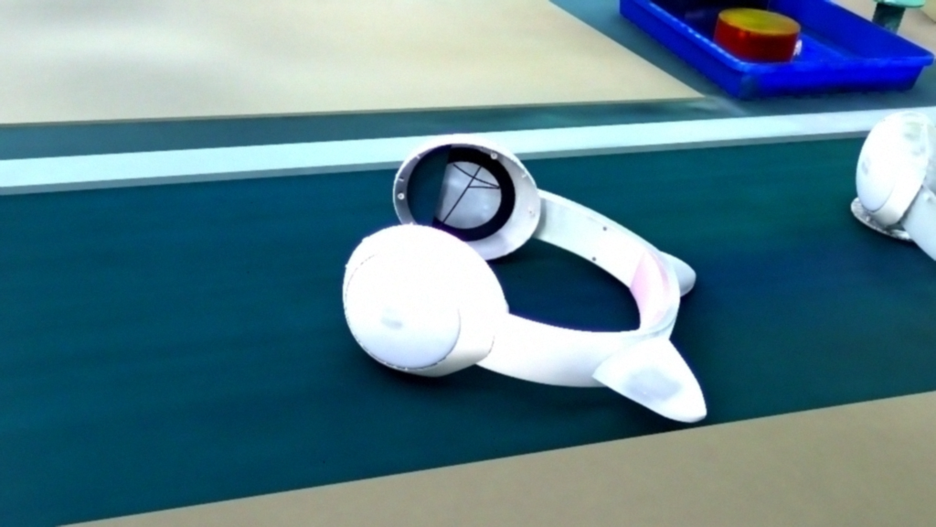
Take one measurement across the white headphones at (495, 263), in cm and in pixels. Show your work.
True span ≈ 17.5 cm
Endpoints: (362, 240), (680, 296)
Span in pixels = √((680 − 362)² + (296 − 240)²) = 323 px
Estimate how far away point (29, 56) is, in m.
0.815
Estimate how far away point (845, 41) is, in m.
1.011
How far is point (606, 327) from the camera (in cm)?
55.2
